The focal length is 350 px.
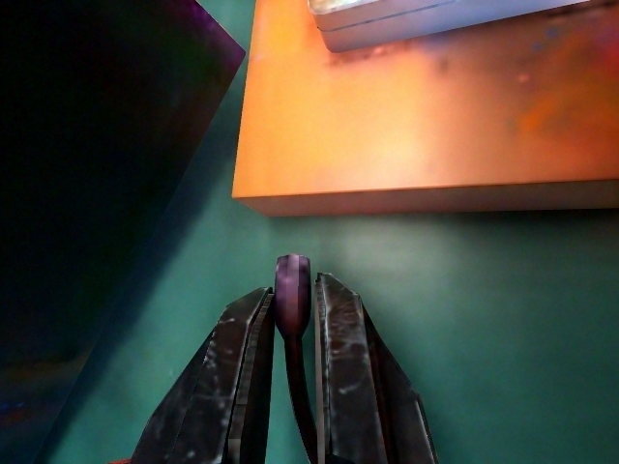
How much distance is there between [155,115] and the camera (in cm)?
9.7

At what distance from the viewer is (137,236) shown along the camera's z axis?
112 millimetres

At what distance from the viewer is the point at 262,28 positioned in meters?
0.111

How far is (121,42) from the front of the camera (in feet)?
0.270

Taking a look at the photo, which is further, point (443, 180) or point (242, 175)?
point (242, 175)

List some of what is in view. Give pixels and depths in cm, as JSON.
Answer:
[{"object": "black cable", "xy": [296, 292], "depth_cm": 8.3}]

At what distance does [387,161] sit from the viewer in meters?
0.086

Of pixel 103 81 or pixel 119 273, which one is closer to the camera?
pixel 103 81

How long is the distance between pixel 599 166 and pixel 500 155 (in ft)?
0.058

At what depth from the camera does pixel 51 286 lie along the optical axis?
98 millimetres

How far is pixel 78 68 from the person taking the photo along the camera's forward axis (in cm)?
7.8

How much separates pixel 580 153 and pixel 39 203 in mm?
122

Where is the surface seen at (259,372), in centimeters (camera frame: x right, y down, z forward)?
(-0.9, 2.5, 6.2)

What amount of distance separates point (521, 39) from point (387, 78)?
0.031m

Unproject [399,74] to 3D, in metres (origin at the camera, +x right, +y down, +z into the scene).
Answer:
(0.023, -0.040, 0.090)

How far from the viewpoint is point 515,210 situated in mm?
92

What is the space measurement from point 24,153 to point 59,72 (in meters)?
0.019
